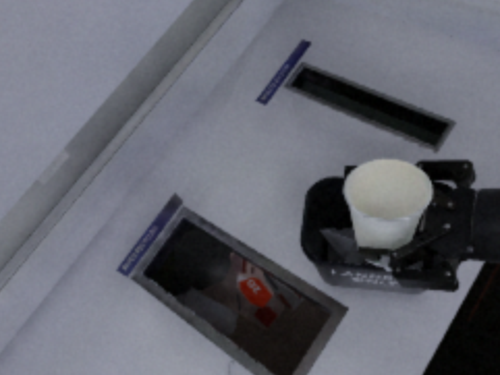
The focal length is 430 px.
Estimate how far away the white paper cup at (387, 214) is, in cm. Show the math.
Real size ≈ 9.9 cm
Edges: (387, 159), (387, 248)
Size in pixels = 248 - 159 = 89 px
Depth = focal length * real size / size in pixels = 430 * 9.9 / 89 = 47.8 cm
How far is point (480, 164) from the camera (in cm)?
71.4
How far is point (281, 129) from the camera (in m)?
0.83
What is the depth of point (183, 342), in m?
0.70
